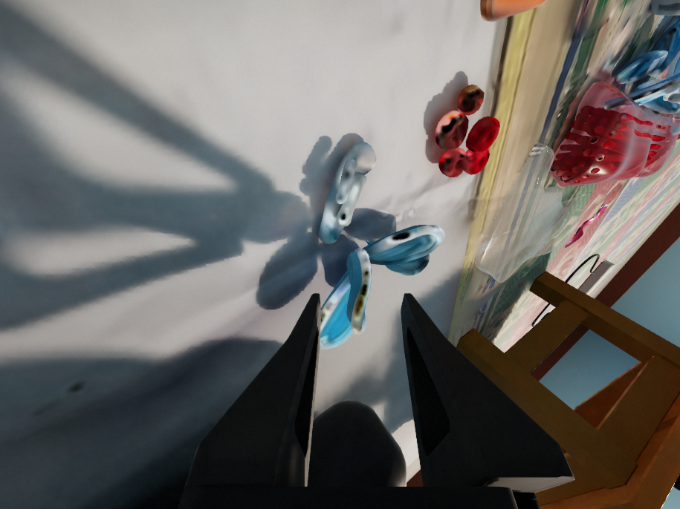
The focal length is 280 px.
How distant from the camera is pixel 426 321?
0.11 m

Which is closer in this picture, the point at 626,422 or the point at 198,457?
the point at 198,457

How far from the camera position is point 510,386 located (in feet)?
1.34

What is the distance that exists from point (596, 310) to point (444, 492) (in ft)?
1.98

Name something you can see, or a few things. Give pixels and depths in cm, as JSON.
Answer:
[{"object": "small red flower", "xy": [449, 139], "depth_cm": 15.5}, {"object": "blue flower", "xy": [400, 254], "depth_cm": 15.5}, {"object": "clear plastic sleeve", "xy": [525, 230], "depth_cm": 30.4}]

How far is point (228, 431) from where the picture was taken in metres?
0.07

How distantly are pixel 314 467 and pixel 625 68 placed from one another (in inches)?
15.61

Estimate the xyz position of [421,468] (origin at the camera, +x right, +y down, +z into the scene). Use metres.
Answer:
(0.032, 0.084, 0.110)

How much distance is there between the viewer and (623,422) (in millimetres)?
366

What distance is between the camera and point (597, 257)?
906 millimetres

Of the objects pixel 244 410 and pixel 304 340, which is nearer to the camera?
pixel 244 410

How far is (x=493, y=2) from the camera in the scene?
0.08 m

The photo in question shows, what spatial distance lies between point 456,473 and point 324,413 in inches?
5.28

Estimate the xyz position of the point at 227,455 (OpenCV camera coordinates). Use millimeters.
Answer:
(-25, 45, 63)

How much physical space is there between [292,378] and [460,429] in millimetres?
48

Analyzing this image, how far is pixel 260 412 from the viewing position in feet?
0.24

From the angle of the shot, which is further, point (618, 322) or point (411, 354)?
point (618, 322)

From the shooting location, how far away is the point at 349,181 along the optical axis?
12.9 centimetres
